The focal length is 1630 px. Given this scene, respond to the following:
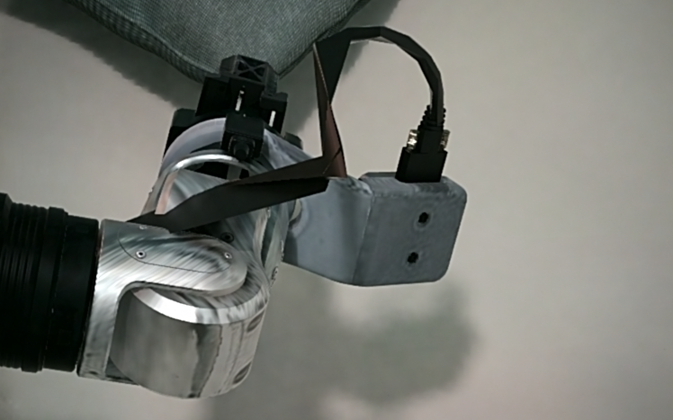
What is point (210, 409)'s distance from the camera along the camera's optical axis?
2.818 feet

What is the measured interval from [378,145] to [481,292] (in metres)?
0.115

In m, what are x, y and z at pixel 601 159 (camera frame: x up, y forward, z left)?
(0.030, 0.978, -0.159)

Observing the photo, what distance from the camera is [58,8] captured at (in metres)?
1.018

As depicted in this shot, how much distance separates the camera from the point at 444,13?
103.6cm

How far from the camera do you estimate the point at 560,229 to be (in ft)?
3.096

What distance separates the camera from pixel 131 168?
37.10 inches

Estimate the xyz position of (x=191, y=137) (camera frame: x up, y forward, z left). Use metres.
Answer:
(0.032, 0.708, 0.063)

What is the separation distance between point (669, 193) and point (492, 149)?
10.8 centimetres

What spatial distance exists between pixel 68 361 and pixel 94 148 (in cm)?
36.9

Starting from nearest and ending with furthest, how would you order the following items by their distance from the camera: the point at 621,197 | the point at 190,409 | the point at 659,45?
1. the point at 190,409
2. the point at 621,197
3. the point at 659,45

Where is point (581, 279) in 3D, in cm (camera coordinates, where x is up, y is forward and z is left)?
(-3.9, 92.7, -14.0)

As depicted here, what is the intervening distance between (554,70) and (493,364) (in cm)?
21.9

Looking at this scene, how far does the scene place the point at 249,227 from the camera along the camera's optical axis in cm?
63.4

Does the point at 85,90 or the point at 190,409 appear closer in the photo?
the point at 190,409

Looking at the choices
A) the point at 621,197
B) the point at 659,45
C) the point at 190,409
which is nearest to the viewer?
the point at 190,409

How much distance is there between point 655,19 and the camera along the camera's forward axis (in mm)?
1054

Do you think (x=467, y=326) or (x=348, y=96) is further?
(x=348, y=96)

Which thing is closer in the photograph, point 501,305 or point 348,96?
point 501,305

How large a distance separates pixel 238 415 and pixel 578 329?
0.198 m

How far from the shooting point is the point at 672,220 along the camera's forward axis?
37.67 inches

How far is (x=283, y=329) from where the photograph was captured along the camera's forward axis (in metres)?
0.886

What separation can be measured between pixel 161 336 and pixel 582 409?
35.9 centimetres
